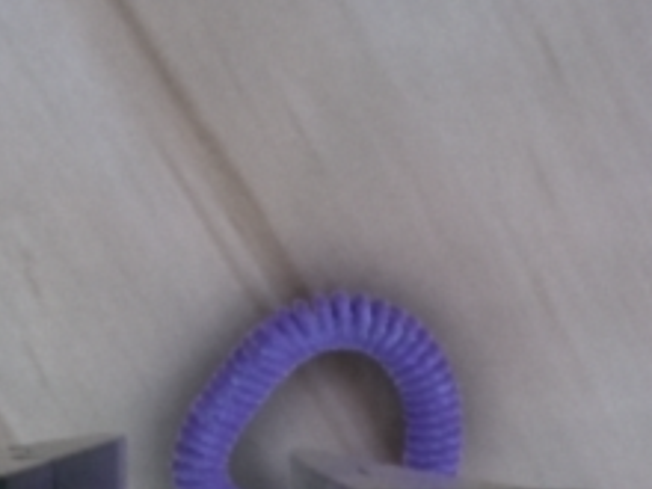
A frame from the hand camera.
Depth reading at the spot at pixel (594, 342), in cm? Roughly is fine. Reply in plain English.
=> 24 centimeters.
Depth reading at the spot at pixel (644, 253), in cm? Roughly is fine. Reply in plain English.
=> 24 centimeters.
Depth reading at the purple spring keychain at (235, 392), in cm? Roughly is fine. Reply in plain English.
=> 23 centimeters.
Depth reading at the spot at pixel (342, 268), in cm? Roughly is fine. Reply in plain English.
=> 24 centimeters.
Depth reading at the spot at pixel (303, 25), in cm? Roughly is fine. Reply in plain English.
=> 23 centimeters.
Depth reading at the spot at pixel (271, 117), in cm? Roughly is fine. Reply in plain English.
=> 23 centimeters.
